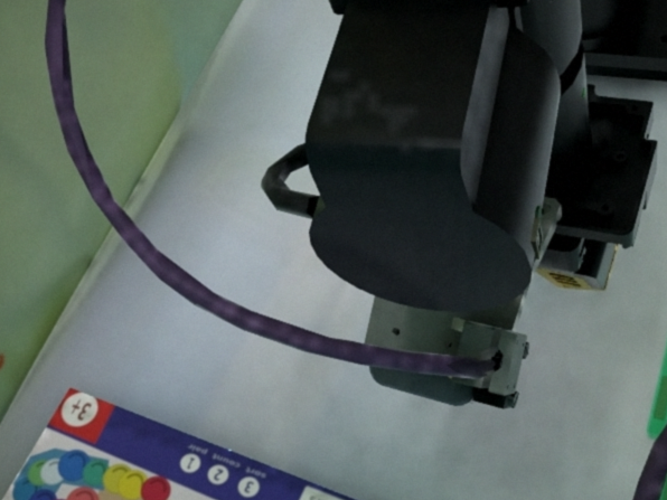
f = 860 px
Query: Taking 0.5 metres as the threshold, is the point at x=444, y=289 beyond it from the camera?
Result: no
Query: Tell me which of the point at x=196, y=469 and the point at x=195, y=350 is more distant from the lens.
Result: point at x=195, y=350
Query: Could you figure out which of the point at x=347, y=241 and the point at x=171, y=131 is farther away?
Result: point at x=171, y=131
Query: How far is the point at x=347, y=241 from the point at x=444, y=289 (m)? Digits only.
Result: 0.030
